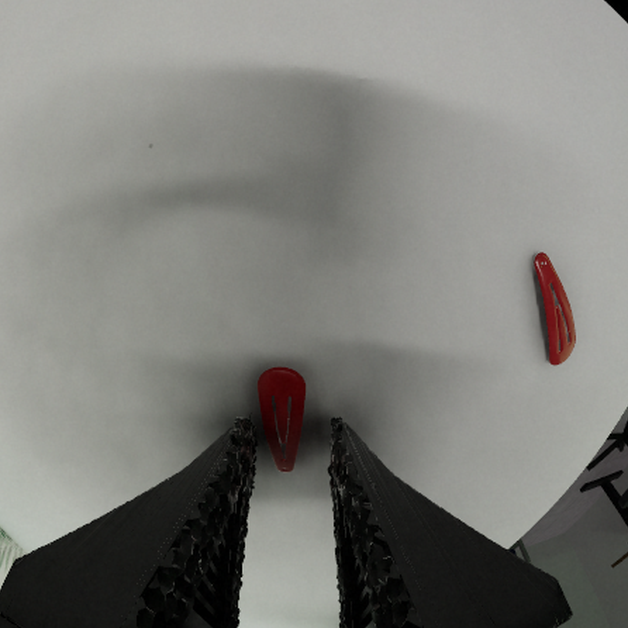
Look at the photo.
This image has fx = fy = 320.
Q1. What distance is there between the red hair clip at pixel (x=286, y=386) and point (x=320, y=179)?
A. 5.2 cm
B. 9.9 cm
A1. A

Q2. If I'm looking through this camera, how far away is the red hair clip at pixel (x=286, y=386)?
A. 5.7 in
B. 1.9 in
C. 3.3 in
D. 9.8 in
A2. C

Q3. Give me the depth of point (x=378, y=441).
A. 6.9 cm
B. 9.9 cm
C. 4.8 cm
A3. B

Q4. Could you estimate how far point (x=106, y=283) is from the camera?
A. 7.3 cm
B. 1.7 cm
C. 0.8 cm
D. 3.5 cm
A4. A

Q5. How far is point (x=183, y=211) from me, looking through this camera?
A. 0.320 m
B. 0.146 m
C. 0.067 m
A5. C

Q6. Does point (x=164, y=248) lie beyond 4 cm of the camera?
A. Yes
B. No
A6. A

